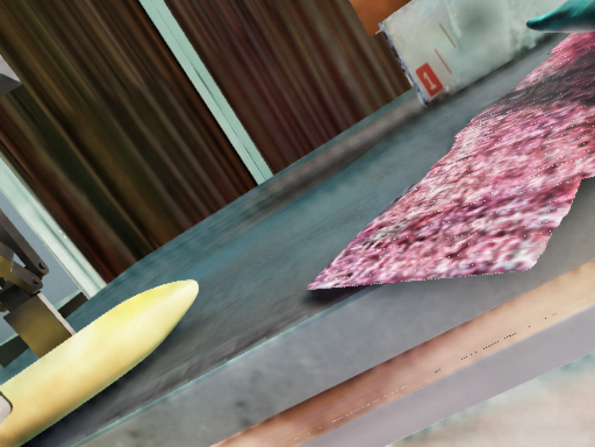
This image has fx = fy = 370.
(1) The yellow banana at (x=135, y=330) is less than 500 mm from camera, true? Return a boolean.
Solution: True
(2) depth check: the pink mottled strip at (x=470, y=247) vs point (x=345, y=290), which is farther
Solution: Point (x=345, y=290).
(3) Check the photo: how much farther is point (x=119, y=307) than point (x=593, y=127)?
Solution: 67 mm.
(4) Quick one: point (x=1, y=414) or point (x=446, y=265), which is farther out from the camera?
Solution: Point (x=1, y=414).
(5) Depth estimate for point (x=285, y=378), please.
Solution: 149 mm.
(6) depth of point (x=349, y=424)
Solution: 130 mm.
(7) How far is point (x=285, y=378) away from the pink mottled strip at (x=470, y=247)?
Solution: 88 mm.
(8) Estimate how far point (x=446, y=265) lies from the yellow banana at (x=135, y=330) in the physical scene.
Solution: 158 mm.
